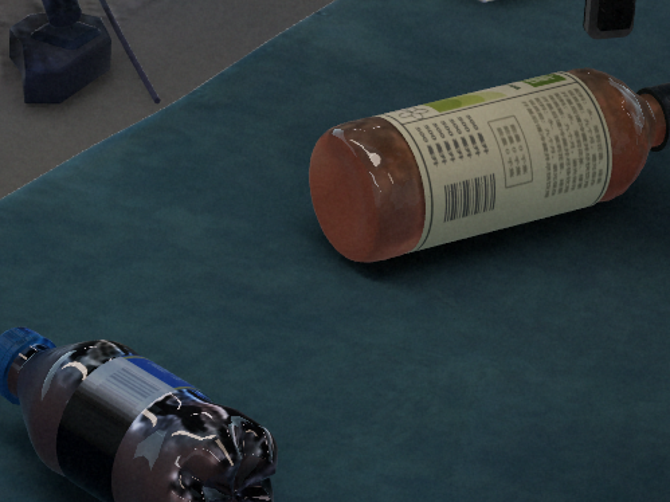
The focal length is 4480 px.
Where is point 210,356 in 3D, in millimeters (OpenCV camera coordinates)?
(-55, 47, 1979)

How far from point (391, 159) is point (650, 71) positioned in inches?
10.55

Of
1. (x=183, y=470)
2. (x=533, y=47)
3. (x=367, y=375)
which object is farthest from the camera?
(x=533, y=47)

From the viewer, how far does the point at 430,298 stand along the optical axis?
2037mm

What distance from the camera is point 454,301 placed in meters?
2.036

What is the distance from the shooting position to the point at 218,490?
5.955 ft

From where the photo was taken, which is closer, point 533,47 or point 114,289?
point 114,289

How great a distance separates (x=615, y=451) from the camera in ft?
6.313

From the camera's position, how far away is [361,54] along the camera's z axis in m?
2.260

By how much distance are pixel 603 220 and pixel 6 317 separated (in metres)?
0.299

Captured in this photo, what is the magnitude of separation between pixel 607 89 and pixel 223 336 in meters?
0.232

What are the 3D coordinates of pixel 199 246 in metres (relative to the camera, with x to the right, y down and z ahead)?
(-0.063, -0.002, 2.070)

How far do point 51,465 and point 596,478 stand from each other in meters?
0.233

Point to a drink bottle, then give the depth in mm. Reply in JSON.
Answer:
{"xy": [510, 168], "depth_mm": 2059}

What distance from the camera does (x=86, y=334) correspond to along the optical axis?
1.990m

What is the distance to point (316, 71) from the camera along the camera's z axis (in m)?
2.239

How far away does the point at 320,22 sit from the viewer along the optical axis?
90.20 inches

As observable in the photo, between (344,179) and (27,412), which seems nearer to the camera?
(27,412)
